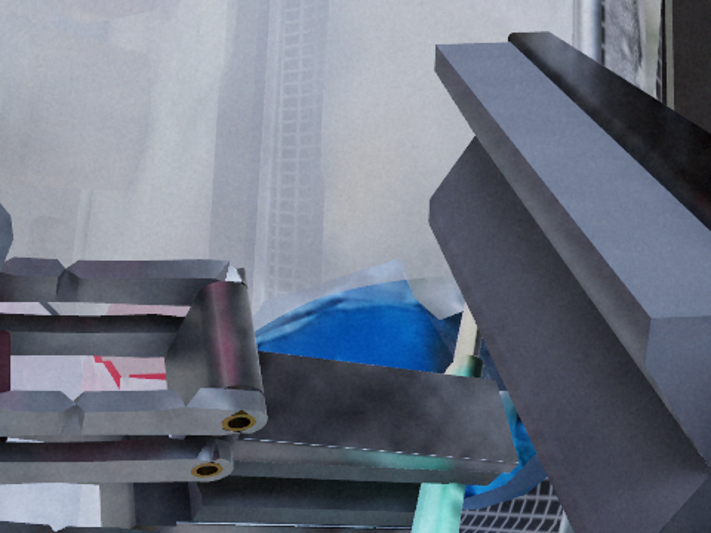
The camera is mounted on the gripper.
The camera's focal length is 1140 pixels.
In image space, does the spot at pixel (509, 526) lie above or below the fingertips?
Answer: Below
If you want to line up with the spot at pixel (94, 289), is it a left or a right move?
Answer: left
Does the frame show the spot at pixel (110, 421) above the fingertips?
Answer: No
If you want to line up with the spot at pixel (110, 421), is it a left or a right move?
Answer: left
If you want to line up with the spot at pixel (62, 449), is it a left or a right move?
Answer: left
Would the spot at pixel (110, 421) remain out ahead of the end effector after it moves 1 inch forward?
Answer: Yes
